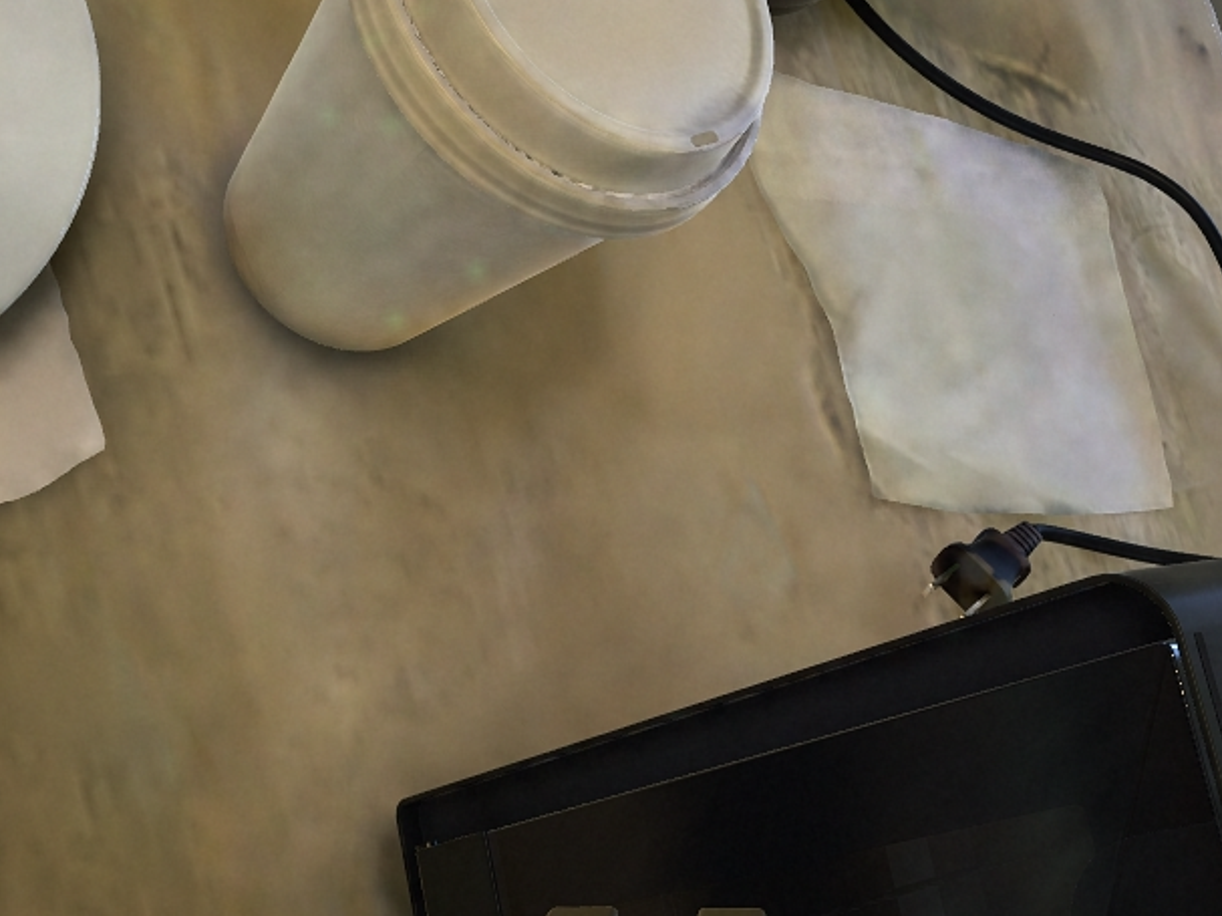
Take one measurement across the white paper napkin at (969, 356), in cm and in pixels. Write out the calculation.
Actual size: about 14.1 cm
Endpoints: (911, 110), (1006, 513)
Size in pixels = sqrt((1006 - 911)^2 + (513 - 110)^2) = 414 px
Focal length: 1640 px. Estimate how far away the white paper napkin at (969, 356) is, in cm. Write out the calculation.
Depth = focal length * actual size / size in pixels = 1640 * 14.1 / 414 = 55.9 cm
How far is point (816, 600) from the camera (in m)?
0.460
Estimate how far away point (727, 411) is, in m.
0.461
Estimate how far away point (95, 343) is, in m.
0.354
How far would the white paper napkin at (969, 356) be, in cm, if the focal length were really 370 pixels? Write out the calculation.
Depth = focal length * actual size / size in pixels = 370 * 14.1 / 414 = 12.6 cm
